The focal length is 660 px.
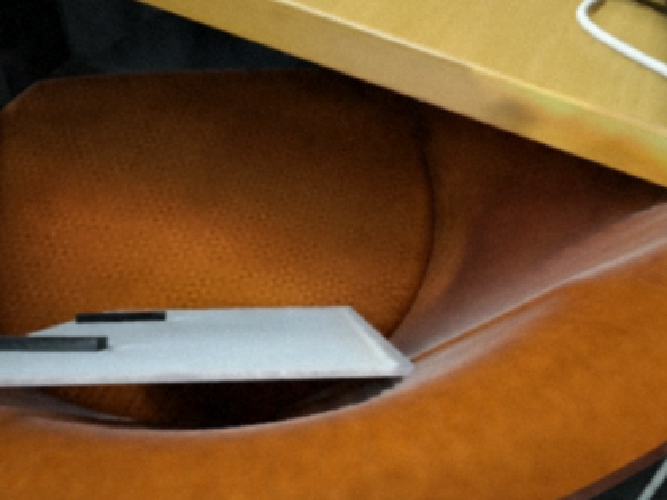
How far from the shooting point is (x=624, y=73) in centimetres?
29.6

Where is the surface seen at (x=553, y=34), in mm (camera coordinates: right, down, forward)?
(107, -106, 315)

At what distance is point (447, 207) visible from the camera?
2.115 feet

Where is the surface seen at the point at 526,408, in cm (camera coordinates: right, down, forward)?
(3.9, 3.2, 13.1)

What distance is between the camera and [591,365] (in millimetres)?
138

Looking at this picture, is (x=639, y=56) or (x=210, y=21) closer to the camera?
(x=639, y=56)

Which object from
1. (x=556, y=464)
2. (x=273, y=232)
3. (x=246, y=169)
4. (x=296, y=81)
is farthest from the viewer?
(x=296, y=81)

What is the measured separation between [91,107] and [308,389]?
1.228 feet

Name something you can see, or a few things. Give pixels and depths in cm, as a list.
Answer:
- grey board (189, 350): 31.0 cm

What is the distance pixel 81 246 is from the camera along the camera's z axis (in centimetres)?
57.5

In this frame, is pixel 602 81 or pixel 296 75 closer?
pixel 602 81

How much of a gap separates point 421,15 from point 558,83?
0.075m

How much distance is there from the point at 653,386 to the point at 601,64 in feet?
0.693

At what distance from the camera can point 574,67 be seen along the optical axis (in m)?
0.296

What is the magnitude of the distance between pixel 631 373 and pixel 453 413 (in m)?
0.039

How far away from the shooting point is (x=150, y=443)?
139mm

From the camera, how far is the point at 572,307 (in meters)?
0.160

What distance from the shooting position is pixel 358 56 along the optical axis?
0.316 m
